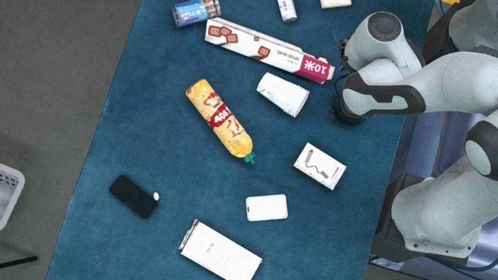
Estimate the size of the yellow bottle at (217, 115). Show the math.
Physical span ≈ 21.2 cm
Edge pixels: (193, 83), (247, 154)
Span in the image = √((247 − 193)² + (154 − 83)²) = 89 px
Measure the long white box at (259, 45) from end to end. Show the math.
Physical span ≈ 33.0 cm
Edge pixels: (206, 26), (332, 73)
Span in the image = √((332 − 206)² + (73 − 26)²) = 134 px
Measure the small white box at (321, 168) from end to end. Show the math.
Physical span ≈ 11.2 cm
Edge pixels: (299, 154), (338, 179)
Span in the image = √((338 − 299)² + (179 − 154)²) = 46 px
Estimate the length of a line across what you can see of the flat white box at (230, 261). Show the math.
Physical span ≈ 17.2 cm
Edge pixels: (189, 237), (253, 275)
Span in the image = √((253 − 189)² + (275 − 237)²) = 74 px
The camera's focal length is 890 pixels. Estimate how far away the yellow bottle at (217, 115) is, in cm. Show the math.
Distance = focal length × physical span ÷ span in the image = 890 × 21.2 ÷ 89 = 212.0 cm
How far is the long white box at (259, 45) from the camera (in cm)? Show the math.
Distance = focal length × physical span ÷ span in the image = 890 × 33.0 ÷ 134 = 219.2 cm
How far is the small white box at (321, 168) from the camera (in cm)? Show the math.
Distance = focal length × physical span ÷ span in the image = 890 × 11.2 ÷ 46 = 216.7 cm
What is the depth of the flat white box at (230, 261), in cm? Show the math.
Distance = focal length × physical span ÷ span in the image = 890 × 17.2 ÷ 74 = 206.9 cm
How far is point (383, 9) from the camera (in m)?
2.284
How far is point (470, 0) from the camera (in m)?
2.295
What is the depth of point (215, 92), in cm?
213.9
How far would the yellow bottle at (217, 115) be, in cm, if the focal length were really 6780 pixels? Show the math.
Distance = focal length × physical span ÷ span in the image = 6780 × 21.2 ÷ 89 = 1615.0 cm
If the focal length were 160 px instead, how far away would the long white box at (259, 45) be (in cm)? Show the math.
Distance = focal length × physical span ÷ span in the image = 160 × 33.0 ÷ 134 = 39.4 cm
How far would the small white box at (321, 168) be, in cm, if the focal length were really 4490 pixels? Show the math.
Distance = focal length × physical span ÷ span in the image = 4490 × 11.2 ÷ 46 = 1093.2 cm
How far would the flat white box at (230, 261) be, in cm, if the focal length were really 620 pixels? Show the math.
Distance = focal length × physical span ÷ span in the image = 620 × 17.2 ÷ 74 = 144.1 cm
